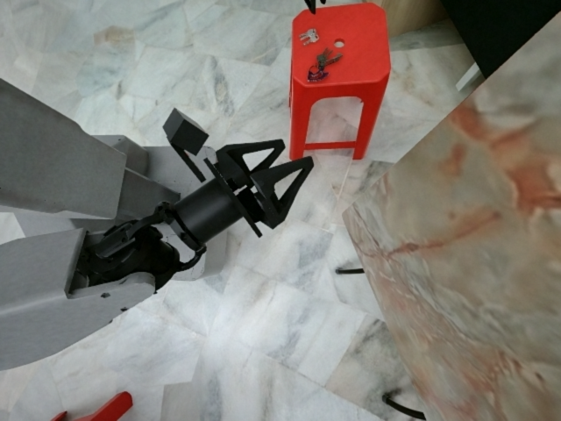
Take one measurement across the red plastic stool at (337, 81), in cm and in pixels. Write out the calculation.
Physical span ~ 28.1 cm
Opposite edges: (290, 81), (388, 81)
Span in pixels = 388 - 290 = 98 px
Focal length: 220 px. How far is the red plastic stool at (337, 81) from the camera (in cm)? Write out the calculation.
Depth = focal length * physical span / span in pixels = 220 * 28.1 / 98 = 63.1 cm
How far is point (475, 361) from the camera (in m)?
0.34
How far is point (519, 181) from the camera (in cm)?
20.2
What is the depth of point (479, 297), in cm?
29.5
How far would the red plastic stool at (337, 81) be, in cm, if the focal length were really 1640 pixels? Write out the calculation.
Depth = focal length * physical span / span in pixels = 1640 * 28.1 / 98 = 470.2 cm
